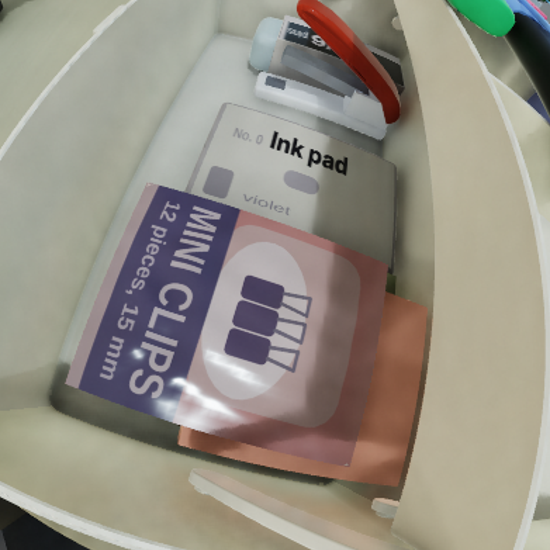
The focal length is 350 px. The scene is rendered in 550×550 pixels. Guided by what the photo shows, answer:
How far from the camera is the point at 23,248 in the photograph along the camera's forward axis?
0.249 feet

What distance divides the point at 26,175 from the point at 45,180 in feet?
0.033

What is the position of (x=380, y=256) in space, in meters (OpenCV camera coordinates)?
(0.046, -0.008, 0.147)

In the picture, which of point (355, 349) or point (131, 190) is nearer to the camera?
point (355, 349)

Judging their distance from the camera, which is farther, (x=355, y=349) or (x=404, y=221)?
(x=404, y=221)

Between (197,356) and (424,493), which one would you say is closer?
(424,493)

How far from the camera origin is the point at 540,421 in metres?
0.028

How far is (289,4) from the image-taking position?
184 mm

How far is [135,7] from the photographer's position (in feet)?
0.298

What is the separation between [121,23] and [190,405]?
0.123 m

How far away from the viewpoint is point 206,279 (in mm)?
93

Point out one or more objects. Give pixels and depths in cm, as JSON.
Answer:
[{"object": "purple pink packet", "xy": [199, 269], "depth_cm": 9.3}, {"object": "green capped marker", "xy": [462, 11], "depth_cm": 6.9}]

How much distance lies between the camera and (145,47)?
4.42 inches

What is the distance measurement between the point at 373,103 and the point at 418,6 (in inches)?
3.51

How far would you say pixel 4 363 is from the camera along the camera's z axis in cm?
7.6

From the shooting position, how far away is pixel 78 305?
123 millimetres

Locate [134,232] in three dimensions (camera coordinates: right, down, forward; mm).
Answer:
(-40, -13, 94)
